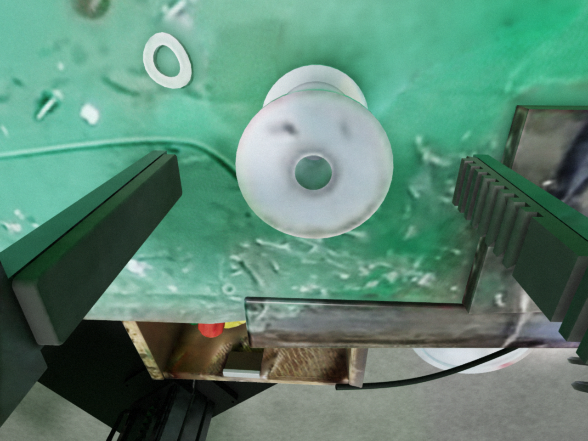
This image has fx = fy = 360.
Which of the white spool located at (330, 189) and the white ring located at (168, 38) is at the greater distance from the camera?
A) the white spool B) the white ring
B
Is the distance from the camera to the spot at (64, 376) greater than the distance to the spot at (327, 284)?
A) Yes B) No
A
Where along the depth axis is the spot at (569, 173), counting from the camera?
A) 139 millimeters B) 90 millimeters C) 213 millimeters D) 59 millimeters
A
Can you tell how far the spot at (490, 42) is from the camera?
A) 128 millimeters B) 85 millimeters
A
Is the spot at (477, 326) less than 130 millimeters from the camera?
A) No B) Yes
A
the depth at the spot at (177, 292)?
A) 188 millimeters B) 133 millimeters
A
